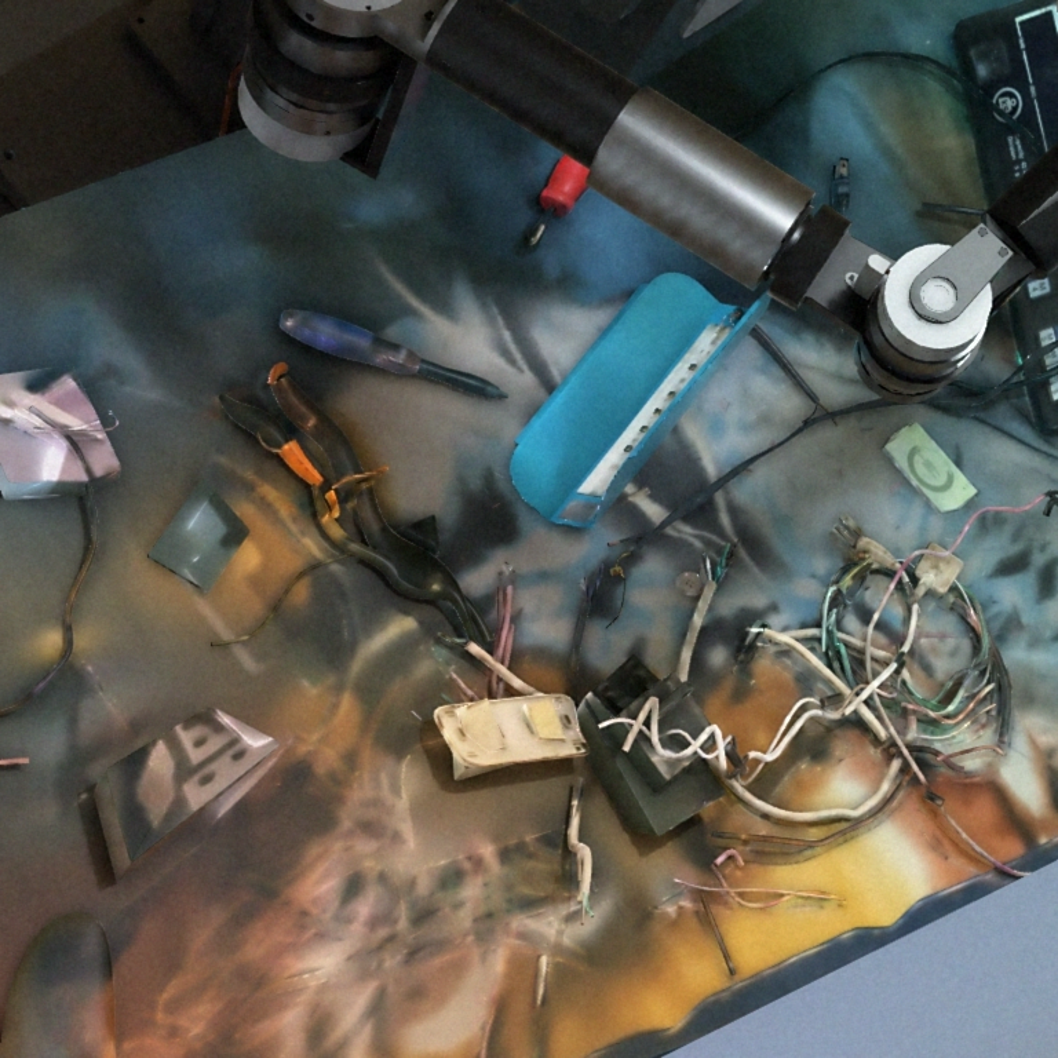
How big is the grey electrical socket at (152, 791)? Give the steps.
Physical size ≈ 11.0 cm
Endpoints: (103, 833), (238, 720)
Size in pixels = √((238 − 103)² + (833 − 720)²) = 176 px
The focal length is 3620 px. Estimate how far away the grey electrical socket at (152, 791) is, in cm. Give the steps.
Distance from the camera = focal length × physical size / size in pixels = 3620 × 11.0 / 176 = 226.2 cm
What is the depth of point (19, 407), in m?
2.35
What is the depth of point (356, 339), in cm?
244.6
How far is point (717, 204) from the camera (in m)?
2.03
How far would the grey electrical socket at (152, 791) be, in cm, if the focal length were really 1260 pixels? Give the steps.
Distance from the camera = focal length × physical size / size in pixels = 1260 × 11.0 / 176 = 78.8 cm
